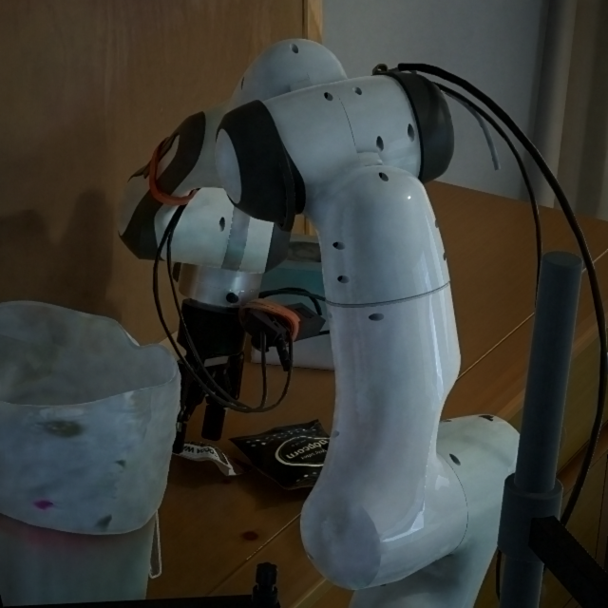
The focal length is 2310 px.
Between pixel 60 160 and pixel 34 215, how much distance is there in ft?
0.234

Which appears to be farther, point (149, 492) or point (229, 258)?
point (229, 258)

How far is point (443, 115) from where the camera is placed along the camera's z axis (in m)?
2.060

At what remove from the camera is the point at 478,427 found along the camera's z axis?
2085 millimetres

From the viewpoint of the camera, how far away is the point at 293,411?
2755mm

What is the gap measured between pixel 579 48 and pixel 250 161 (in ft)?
6.745

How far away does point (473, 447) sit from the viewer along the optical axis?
6.760 ft

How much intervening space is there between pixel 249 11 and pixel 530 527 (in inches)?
50.87

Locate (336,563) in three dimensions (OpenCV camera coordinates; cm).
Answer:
(2.8, 22.2, 197.7)

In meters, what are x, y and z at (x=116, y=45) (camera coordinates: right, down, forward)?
(-0.211, -0.292, 2.608)

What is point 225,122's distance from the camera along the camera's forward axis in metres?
2.042

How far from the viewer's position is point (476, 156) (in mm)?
3922

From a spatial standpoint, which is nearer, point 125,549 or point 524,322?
point 125,549

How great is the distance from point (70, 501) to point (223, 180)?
31.2 centimetres

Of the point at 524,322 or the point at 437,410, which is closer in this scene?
the point at 437,410

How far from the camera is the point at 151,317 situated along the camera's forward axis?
2785 millimetres

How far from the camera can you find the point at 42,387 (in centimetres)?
220.9

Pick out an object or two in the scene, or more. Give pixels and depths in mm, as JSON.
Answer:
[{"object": "snack packet", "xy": [232, 466], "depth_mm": 2584}, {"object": "black popcorn packet", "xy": [300, 463], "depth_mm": 2547}]
